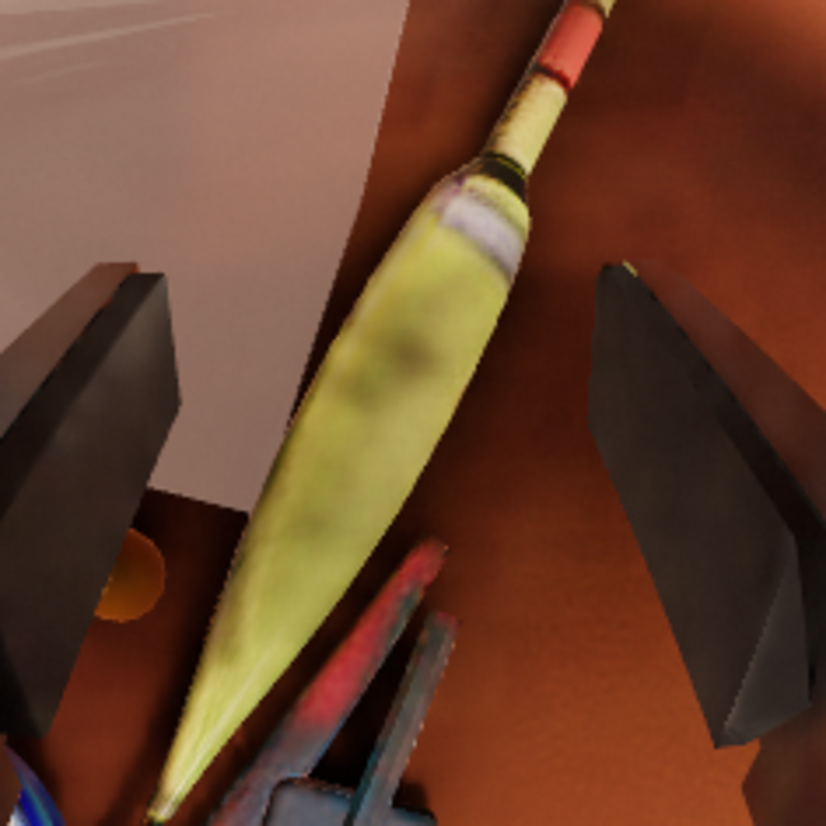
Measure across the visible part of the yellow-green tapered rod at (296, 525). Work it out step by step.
True span ≈ 1.3 cm
Endpoints: (256, 504), (363, 561)
Apparent span = sqrt((363 - 256)^2 + (561 - 504)^2) = 121 px
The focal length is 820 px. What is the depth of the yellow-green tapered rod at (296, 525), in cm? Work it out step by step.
Depth = focal length * true span / apparent span = 820 * 1.3 / 121 = 8.8 cm
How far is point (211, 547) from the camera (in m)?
0.094
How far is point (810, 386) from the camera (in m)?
0.098
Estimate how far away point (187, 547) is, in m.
0.094
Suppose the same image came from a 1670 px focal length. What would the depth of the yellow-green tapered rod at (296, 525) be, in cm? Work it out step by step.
Depth = focal length * true span / apparent span = 1670 * 1.3 / 121 = 17.9 cm
